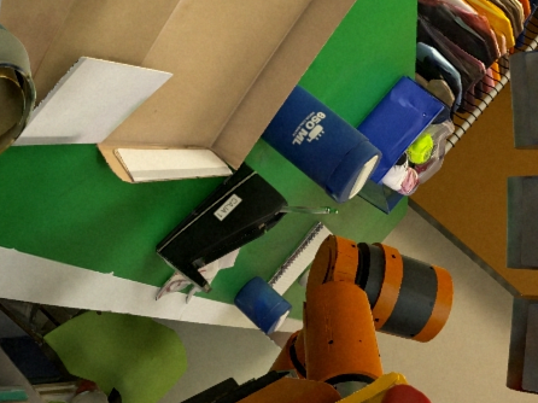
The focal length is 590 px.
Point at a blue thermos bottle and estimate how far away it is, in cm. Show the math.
Position in the image: (320, 136)
Edge pixels: (291, 162), (333, 111)
Size in the image = √((333 - 291)² + (162 - 111)²) = 66 px
Real size ≈ 8.2 cm
Depth = focal length × real size / size in the image = 590 × 8.2 / 66 = 73.3 cm
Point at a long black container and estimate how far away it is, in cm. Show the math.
Position in the image: (257, 200)
Edge pixels: (178, 273), (268, 182)
Size in the image = √((268 - 178)² + (273 - 182)²) = 128 px
Real size ≈ 16.4 cm
Depth = focal length × real size / size in the image = 590 × 16.4 / 128 = 75.6 cm
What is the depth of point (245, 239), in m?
0.786
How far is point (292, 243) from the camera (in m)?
1.271
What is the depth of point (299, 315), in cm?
202.2
